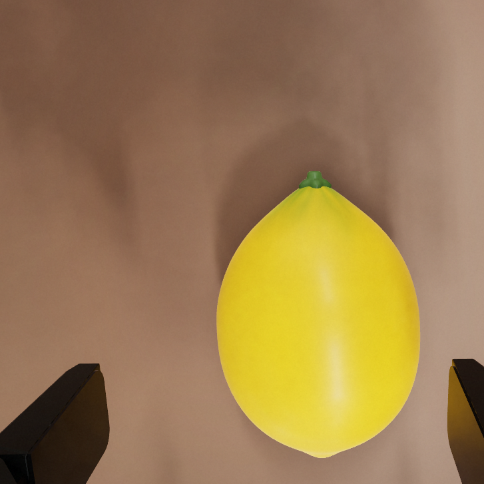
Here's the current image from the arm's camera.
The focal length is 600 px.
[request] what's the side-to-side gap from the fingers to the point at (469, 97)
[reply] Right: 63 mm
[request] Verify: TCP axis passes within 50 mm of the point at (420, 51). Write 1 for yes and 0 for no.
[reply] 0
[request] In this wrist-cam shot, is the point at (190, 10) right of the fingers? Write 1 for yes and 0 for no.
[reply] 0
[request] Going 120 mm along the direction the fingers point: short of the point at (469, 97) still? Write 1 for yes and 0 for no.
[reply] 0
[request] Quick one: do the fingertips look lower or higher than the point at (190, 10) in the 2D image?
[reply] Lower
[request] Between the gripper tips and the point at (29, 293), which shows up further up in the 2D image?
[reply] The point at (29, 293)
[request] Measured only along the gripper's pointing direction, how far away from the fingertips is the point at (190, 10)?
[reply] 69 mm
